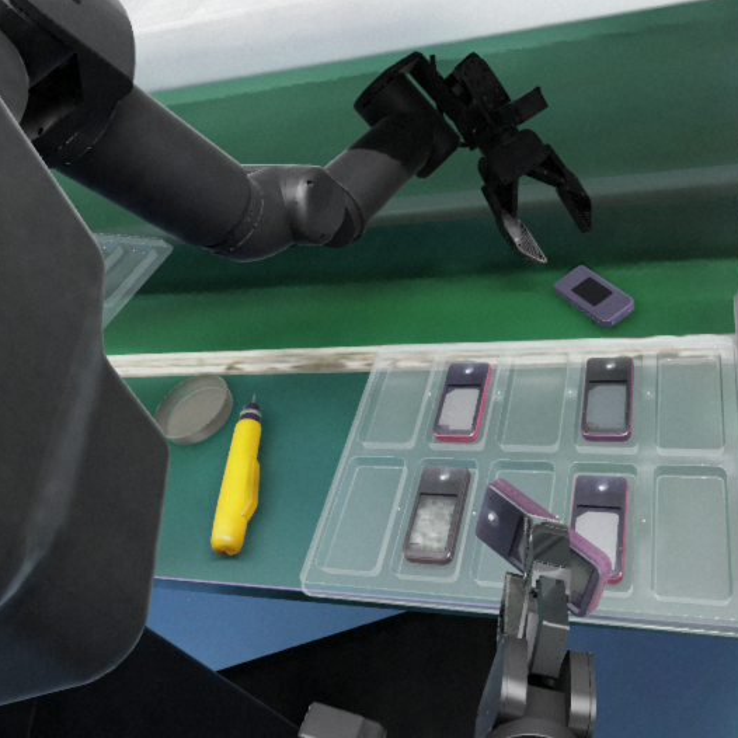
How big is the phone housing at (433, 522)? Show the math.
Real size ≈ 11.0 cm
Opposite edges: (425, 563), (446, 466)
Size in pixels = √((446 - 425)² + (563 - 466)²) = 99 px
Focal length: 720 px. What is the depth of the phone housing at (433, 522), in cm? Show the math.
Depth = focal length × real size / size in pixels = 720 × 11.0 / 99 = 80.0 cm
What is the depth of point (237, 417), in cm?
96.4
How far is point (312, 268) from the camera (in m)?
1.183
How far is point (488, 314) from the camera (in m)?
1.005
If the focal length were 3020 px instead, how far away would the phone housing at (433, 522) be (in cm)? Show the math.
Depth = focal length × real size / size in pixels = 3020 × 11.0 / 99 = 335.6 cm
